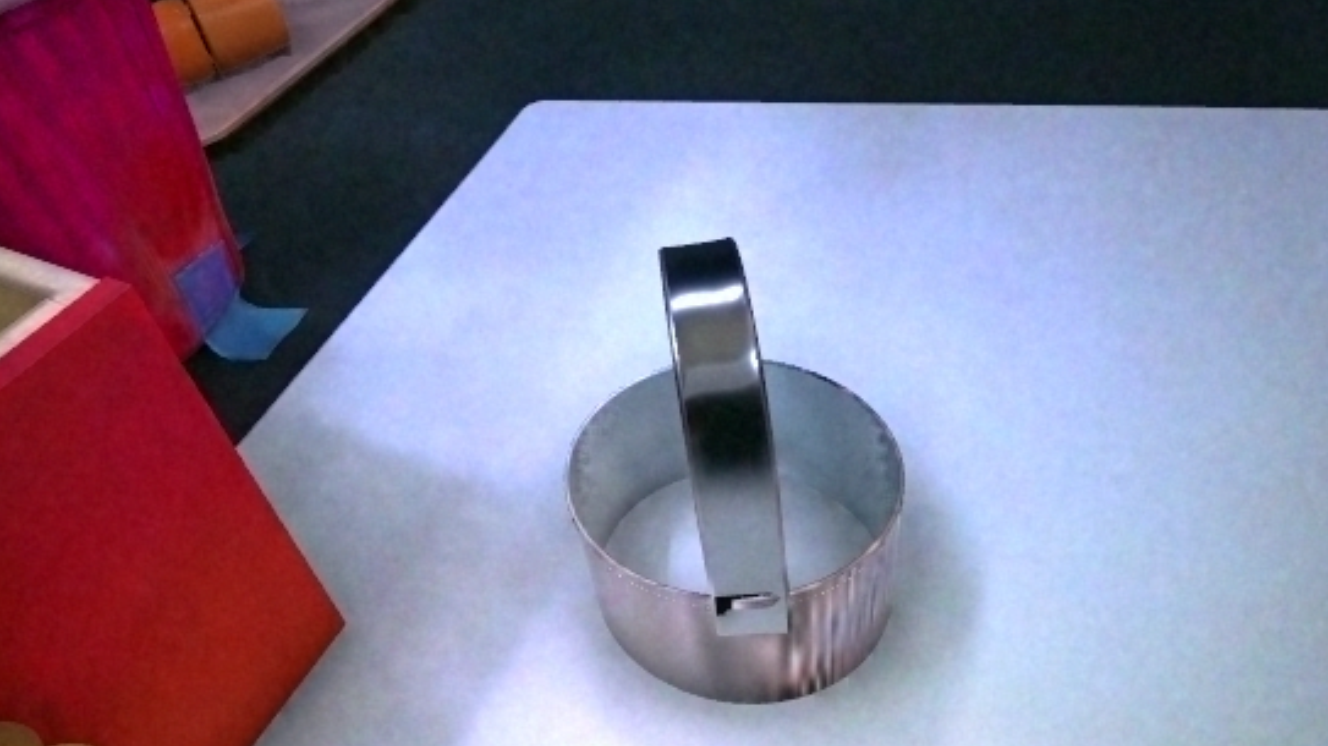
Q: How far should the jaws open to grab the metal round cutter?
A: 59mm
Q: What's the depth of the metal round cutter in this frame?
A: 138mm
